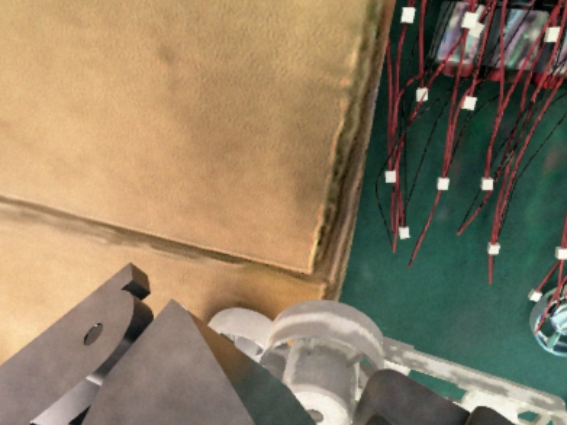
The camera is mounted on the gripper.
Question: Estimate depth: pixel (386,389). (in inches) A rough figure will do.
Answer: I'd estimate 4 inches.

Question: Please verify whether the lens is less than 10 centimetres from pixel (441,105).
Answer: no

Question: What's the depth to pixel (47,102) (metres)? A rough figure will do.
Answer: Maybe 0.17 metres.

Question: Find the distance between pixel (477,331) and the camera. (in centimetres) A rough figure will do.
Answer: The camera is 19 centimetres from pixel (477,331).

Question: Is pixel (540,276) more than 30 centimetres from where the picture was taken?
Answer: no

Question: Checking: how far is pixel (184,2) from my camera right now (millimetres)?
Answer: 133 millimetres.

